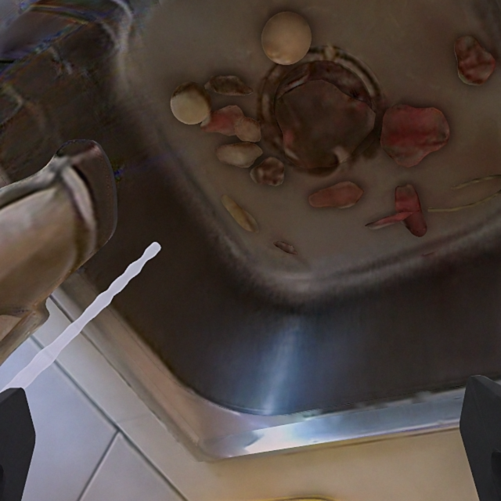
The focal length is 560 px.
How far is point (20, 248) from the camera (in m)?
0.268
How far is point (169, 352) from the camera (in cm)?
49.2
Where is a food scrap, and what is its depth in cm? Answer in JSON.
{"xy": [335, 117], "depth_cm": 50.5}
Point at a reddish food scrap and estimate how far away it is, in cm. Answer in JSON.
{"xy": [349, 192], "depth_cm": 54.1}
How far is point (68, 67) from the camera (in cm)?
45.6
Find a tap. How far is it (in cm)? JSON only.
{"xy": [52, 353], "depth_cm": 22.4}
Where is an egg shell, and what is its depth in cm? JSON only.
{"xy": [277, 37], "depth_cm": 45.6}
